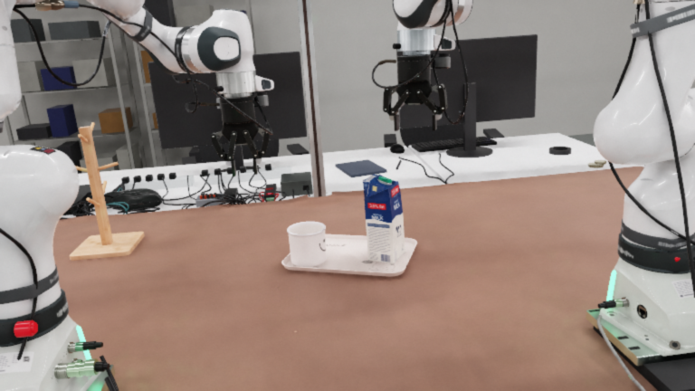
<question>Please report how much more distance separates the camera from the wooden cup rack at (109,240) than from the white cup at (305,244).</question>
<answer>approximately 0.8 ft</answer>
<question>Distance of the white tray at (341,255) from the lens?</question>
<answer>approximately 4.7 ft</answer>
<question>Is the separation between the point at (425,20) and the camera under 2 ft? (yes/no)</question>
<answer>no</answer>
<question>Next: the point at (289,317) or the point at (593,193), which is closer to the camera?</question>
<answer>the point at (289,317)</answer>
<question>I want to know how far the point at (454,163) is from the camera.</question>
<answer>approximately 7.5 ft</answer>
<question>distance from camera to the point at (230,130)?</question>
<answer>approximately 4.2 ft</answer>
